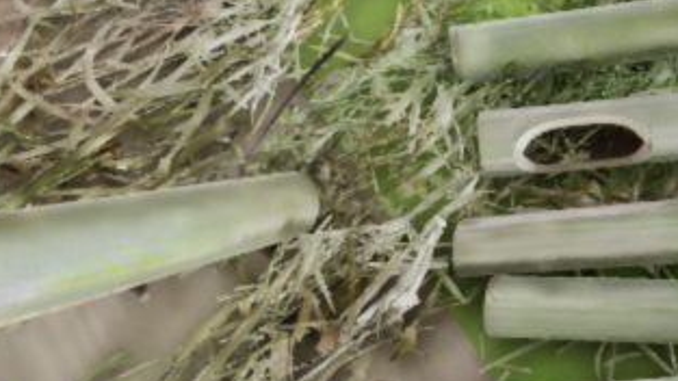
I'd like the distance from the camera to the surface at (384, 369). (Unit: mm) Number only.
496
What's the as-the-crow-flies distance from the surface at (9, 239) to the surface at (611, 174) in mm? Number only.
286
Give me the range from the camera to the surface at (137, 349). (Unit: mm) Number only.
541
